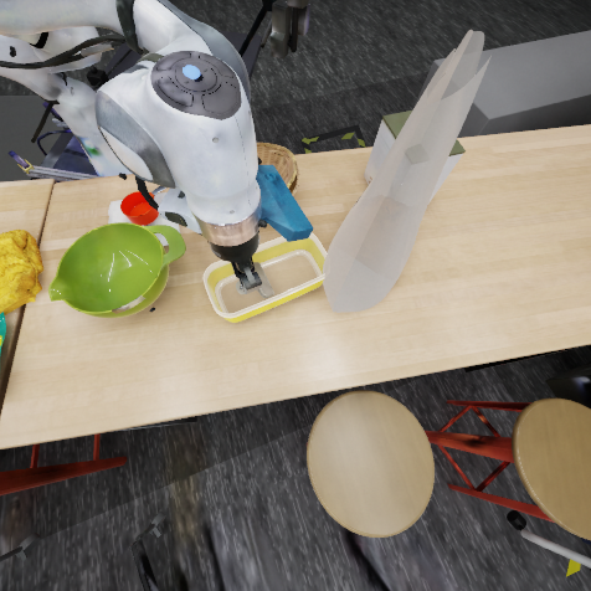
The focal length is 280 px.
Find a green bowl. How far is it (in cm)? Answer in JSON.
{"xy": [126, 255], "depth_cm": 59.0}
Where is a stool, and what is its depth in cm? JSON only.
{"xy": [374, 497], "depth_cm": 69.9}
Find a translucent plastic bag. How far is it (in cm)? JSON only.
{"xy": [420, 158], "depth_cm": 22.7}
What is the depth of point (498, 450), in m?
0.842
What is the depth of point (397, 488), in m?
0.708
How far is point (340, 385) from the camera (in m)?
0.511
